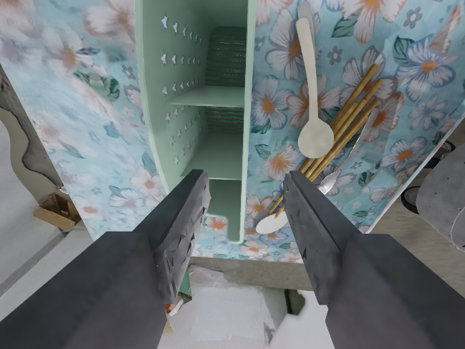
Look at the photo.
Required end-effector translation to the large white spoon near <262, 227>? I need it in inches. Answer in JSON. Count right and up and forward as positive.
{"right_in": 1.5, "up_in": -8.8, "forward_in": 9.0}
Compute the left/right, up/down and forward/back components of the move to the surface at <186, 89>, in the hand frame. I need it in inches. Answer in JSON. Positive means right and up and forward.
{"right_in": -2.2, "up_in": 1.8, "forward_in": 4.2}
In the gripper's frame, what's the up/down move from the current aim to the surface at <185, 87>? I need it in inches. Answer in JSON. Use signs: + is up.
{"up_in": 1.9}
sideways offset the steel spoon near <328, 183> vs gripper
I need it in inches. Answer in JSON. Use signs: + is right.
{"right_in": 6.1}
Next target the surface at <181, 139>: what gripper-frame move gets the fingertips there? I need it in inches. Answer in JSON. Use signs: + is right and up and forward.
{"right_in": -2.4, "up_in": 0.1, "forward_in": 3.6}
would 13 in of forward travel leave the gripper short of the steel spoon near <328, 183>
Answer in JSON.
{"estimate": false}
Estimate how much forward motion is left before the fingertips come level with the beige spoon near <322, 133>. I need it in inches. Answer in JSON.
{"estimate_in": 7.1}
